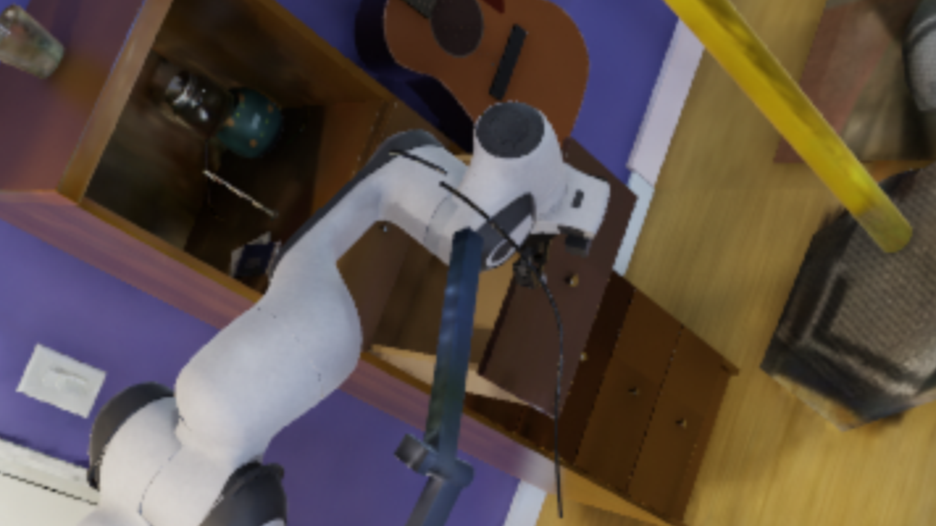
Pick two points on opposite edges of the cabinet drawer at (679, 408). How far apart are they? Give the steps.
Physical span ≈ 35.7 cm
Endpoints: (647, 507), (703, 339)
Span in the image = √((703 - 647)² + (507 - 339)²) = 177 px
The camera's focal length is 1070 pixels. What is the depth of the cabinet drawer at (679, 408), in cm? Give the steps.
Distance from the camera = focal length × physical span / span in the image = 1070 × 35.7 / 177 = 215.8 cm
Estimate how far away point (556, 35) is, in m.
2.122
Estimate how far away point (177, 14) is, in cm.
153.0
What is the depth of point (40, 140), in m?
1.314
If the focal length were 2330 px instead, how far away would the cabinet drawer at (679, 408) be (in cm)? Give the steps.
Distance from the camera = focal length × physical span / span in the image = 2330 × 35.7 / 177 = 469.9 cm
